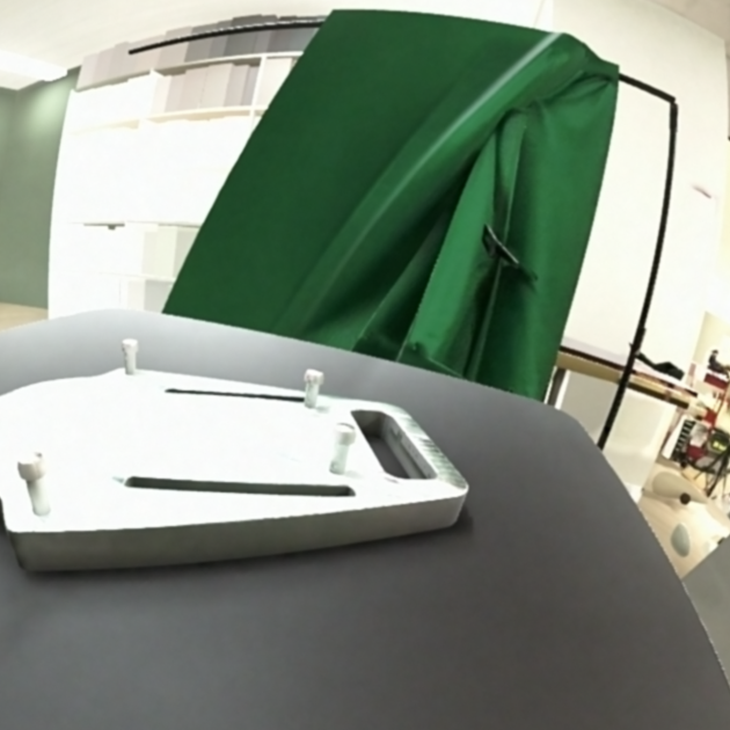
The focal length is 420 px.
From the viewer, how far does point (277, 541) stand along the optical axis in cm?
15.4

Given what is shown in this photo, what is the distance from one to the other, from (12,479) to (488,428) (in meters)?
0.345

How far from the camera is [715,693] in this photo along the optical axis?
96 mm

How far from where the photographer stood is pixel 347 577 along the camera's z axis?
0.500 feet

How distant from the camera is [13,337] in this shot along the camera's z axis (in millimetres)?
363

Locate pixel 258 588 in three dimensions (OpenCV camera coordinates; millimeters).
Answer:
(-39, 83, 136)

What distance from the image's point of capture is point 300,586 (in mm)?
142

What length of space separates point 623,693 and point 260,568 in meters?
0.159

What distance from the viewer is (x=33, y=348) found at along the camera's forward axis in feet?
1.115

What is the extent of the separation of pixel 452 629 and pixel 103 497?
0.479ft

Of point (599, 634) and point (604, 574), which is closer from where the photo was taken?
point (599, 634)

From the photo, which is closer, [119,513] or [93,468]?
[119,513]

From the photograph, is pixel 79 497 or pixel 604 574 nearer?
pixel 79 497

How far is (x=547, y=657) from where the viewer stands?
12.3 cm

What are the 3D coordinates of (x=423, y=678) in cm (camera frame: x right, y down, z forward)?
(2.2, 10.2, 10.9)

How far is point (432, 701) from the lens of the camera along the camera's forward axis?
10.1 centimetres

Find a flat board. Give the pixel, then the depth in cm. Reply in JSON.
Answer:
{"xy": [257, 483], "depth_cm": 17.1}

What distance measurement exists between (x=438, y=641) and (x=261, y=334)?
458 millimetres
